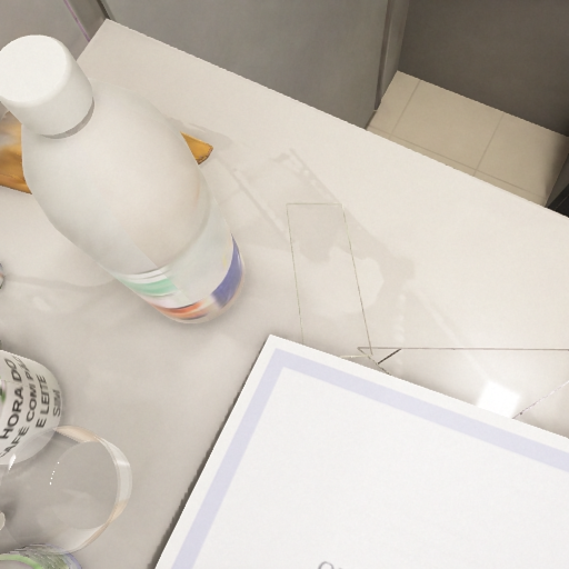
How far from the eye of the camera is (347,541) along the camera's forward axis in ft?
1.202

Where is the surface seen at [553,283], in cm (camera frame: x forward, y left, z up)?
(43.8, -20.8, 0.0)

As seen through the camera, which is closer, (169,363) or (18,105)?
(18,105)

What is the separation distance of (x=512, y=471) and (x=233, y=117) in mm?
354

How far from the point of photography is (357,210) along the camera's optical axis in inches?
18.33

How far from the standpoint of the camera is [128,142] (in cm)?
23.9

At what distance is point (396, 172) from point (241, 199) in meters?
0.131

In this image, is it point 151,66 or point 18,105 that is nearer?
point 18,105

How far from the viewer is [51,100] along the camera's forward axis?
0.661 feet

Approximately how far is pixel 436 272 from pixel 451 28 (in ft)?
5.058

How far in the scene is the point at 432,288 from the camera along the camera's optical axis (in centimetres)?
44.4

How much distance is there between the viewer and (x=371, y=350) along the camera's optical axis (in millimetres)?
431

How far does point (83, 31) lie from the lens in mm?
533

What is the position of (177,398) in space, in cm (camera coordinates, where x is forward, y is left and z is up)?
(43.5, 8.2, -8.7)

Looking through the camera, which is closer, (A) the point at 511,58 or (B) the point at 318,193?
(B) the point at 318,193

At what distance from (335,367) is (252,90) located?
25.8cm

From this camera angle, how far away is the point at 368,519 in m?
0.370
